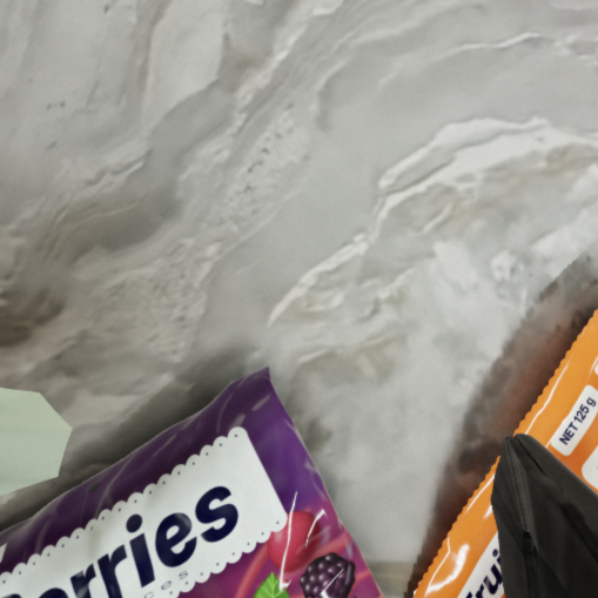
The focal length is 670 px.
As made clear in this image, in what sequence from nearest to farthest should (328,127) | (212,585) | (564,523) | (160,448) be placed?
(564,523) → (212,585) → (160,448) → (328,127)

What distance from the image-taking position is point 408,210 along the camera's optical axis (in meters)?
0.214

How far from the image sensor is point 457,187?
215 mm

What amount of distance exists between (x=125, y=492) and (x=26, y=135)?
0.122m

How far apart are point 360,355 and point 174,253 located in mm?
68

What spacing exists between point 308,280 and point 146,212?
0.188 ft

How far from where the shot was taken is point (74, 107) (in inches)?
8.81

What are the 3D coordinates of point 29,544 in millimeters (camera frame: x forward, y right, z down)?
(189, -76, 69)

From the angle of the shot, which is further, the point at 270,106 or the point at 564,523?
the point at 270,106

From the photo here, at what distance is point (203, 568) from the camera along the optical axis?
17.4cm

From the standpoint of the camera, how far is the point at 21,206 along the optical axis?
0.221 m

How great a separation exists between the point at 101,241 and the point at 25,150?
0.041 metres

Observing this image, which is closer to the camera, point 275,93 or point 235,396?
point 235,396

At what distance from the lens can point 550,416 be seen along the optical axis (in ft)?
0.626

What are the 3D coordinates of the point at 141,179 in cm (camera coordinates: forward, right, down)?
(22.0, -5.1, -3.9)

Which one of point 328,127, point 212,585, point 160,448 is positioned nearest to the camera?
point 212,585

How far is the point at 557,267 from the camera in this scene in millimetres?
210

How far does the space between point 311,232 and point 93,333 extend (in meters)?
0.077

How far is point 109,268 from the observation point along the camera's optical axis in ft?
0.710

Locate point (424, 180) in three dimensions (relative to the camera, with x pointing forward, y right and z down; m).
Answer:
(0.215, 0.040, -0.038)

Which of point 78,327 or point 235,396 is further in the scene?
point 78,327

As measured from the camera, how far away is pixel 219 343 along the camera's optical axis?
8.35 inches

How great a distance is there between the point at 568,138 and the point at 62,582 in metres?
0.199
